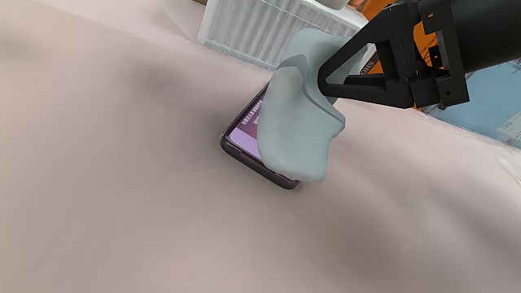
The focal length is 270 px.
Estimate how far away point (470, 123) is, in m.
0.534
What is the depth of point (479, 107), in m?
0.506
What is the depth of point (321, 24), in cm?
31.8
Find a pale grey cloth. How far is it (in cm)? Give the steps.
Pixel: (298, 121)
Opposite edges: (289, 177), (321, 30)
Apparent size = √((321 − 289)² + (177 − 30)²) = 150 px
Physical size ≈ 11.1 cm
Depth = focal length × physical size / apparent size = 270 × 11.1 / 150 = 20.0 cm
